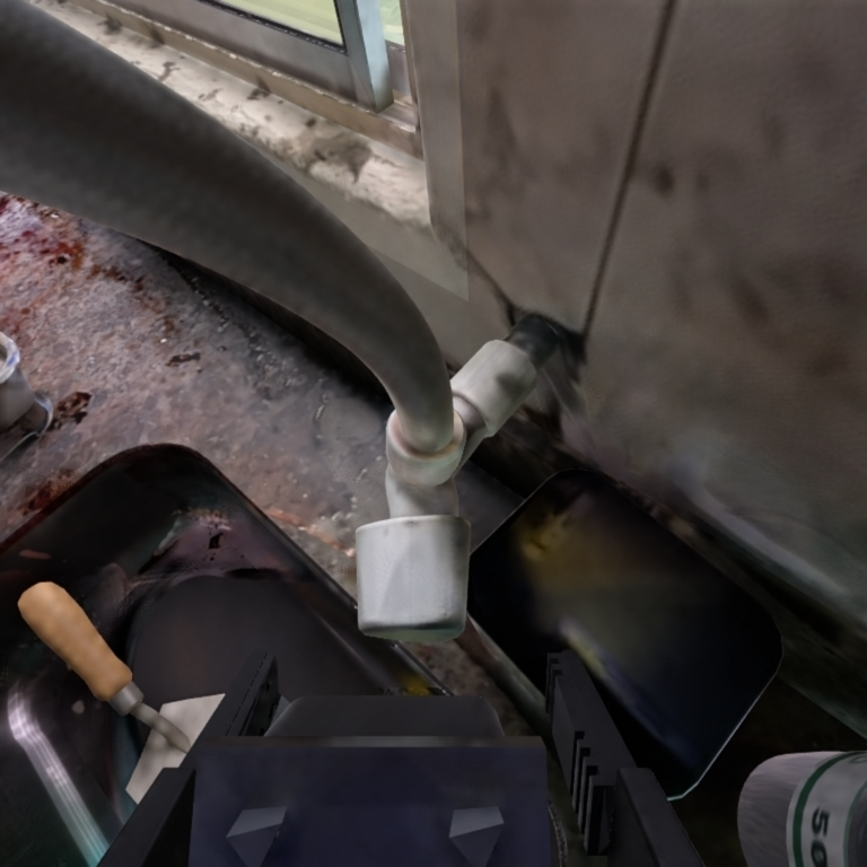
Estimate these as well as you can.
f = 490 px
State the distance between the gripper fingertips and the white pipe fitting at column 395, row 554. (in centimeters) The white pipe fitting at column 395, row 554 lies roughly 5.3cm from the fingertips.
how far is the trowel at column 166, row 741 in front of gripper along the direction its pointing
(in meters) Along where the gripper points, the separation between its tips and the trowel at column 166, row 741 is 0.237m.
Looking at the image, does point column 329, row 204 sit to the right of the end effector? no
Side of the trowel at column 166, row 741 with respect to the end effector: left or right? Measured against the claw, the trowel at column 166, row 741 lies left.
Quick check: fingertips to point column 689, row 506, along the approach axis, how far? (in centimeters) Point column 689, row 506 lies ahead of the gripper tips, along the gripper axis, by 14.2cm.
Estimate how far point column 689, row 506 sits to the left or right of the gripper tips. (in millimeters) The off-center distance of point column 689, row 506 from the gripper centerline is 143mm right.
